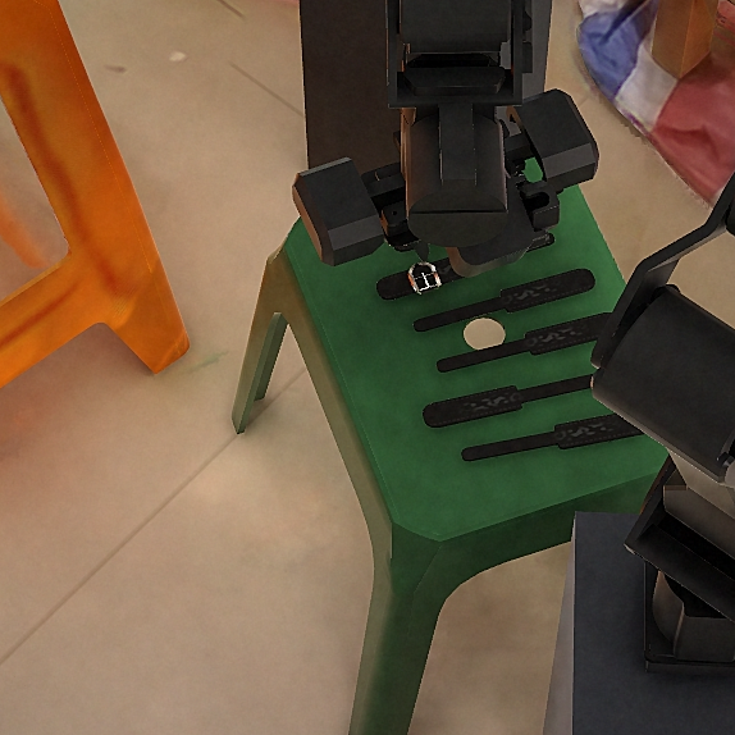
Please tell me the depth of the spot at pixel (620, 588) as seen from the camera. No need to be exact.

Approximately 1.3 m

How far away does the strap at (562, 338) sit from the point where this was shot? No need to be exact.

Approximately 1.5 m

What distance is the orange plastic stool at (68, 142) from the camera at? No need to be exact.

Approximately 1.6 m

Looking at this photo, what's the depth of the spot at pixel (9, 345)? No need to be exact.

Approximately 1.7 m

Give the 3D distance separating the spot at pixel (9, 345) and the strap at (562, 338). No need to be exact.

Approximately 0.4 m

